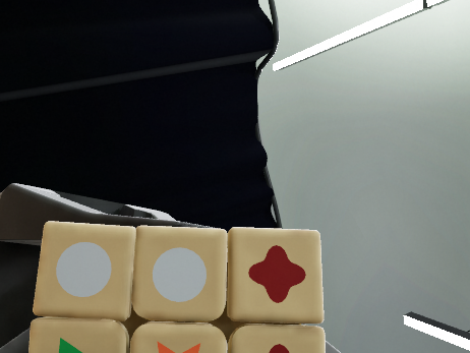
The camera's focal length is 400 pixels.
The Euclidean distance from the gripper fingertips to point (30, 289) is 6.1 cm.
